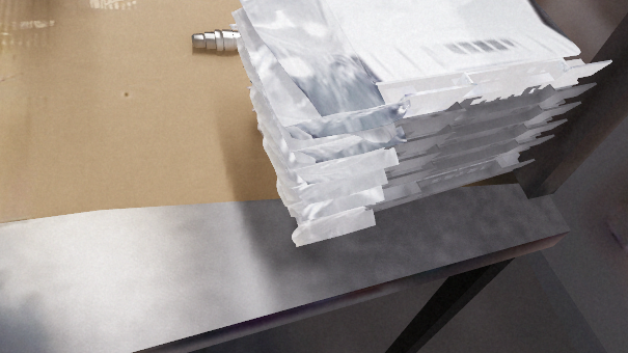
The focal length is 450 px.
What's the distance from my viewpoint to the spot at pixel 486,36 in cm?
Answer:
36.8 cm
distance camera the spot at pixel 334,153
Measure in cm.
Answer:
30.6 cm
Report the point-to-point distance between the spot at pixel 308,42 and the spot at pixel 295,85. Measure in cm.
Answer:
3.9 cm
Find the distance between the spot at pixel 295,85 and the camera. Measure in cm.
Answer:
33.3 cm
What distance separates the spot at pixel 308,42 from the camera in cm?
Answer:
34.5 cm
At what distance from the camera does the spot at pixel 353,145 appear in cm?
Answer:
30.8 cm
